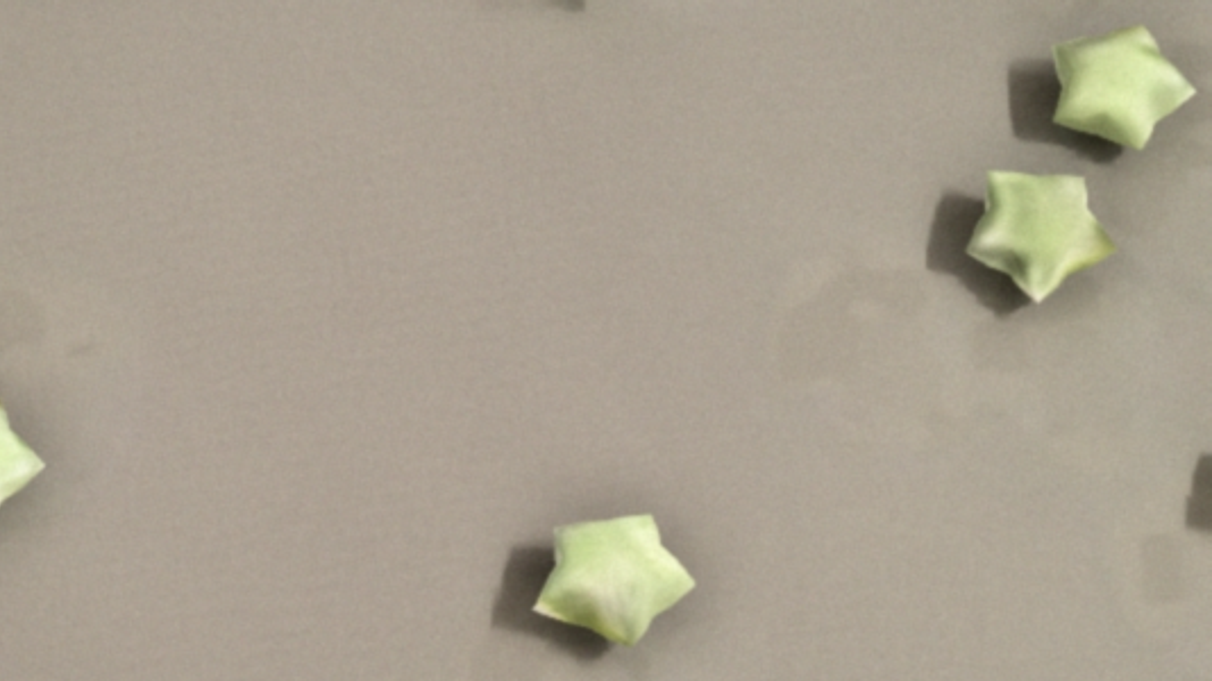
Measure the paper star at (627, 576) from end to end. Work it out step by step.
Physical span ≈ 1.4 cm
Opposite edges: (556, 549), (680, 597)
Span in pixels = √((680 - 556)² + (597 - 549)²) = 133 px
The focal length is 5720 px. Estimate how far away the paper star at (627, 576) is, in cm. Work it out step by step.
Distance = focal length × physical span / span in pixels = 5720 × 1.4 / 133 = 60.2 cm
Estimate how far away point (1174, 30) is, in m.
0.639
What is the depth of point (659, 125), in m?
0.630
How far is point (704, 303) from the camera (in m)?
0.618
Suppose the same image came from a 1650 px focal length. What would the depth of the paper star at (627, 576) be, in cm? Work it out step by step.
Distance = focal length × physical span / span in pixels = 1650 × 1.4 / 133 = 17.4 cm
